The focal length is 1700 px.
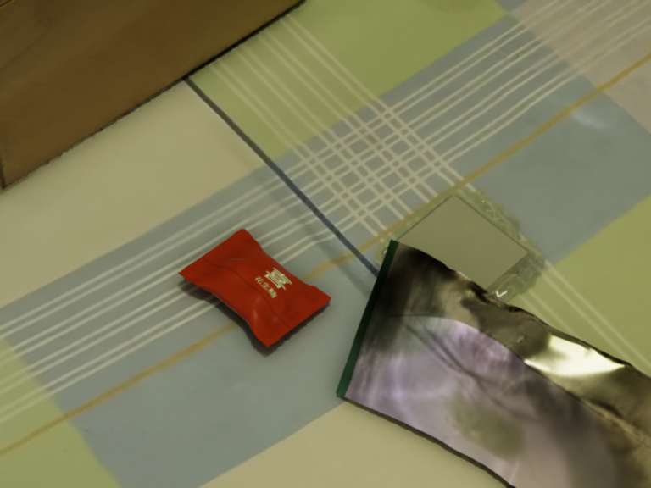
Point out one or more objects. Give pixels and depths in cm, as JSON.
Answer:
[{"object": "red snack packet", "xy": [224, 266], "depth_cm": 86.8}, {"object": "silver foil pouch", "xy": [425, 341], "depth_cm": 81.0}]

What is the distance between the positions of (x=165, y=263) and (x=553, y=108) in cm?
23.5

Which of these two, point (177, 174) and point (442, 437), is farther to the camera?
point (177, 174)

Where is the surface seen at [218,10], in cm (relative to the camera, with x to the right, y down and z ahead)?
(-5.9, -12.9, 94.1)

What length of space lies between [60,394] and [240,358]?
0.09 m

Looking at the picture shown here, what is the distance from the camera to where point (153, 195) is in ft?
3.01

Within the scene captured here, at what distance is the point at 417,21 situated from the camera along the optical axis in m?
0.99

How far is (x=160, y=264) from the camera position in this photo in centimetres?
88.9

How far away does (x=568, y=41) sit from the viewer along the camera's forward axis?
3.192 ft

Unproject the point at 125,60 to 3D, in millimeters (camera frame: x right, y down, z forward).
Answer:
(-108, -99, 913)

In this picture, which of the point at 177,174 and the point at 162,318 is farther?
the point at 177,174

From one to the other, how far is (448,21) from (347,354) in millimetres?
233

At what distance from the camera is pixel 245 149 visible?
0.94 metres

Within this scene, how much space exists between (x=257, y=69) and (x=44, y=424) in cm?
25.2

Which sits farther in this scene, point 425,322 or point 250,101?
point 250,101

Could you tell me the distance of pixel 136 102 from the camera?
37.23 inches

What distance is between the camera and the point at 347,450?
82.4 cm

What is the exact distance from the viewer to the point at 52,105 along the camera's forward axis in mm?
897
